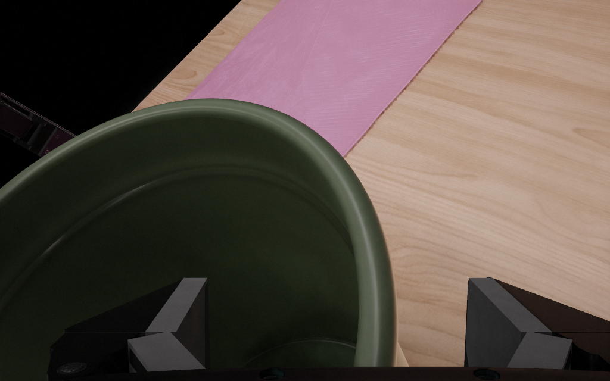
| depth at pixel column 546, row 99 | 424 millimetres |
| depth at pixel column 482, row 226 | 383 millimetres |
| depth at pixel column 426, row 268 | 381 millimetres |
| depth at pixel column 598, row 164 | 377 millimetres |
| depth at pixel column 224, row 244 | 309 millimetres |
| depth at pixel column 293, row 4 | 628 millimetres |
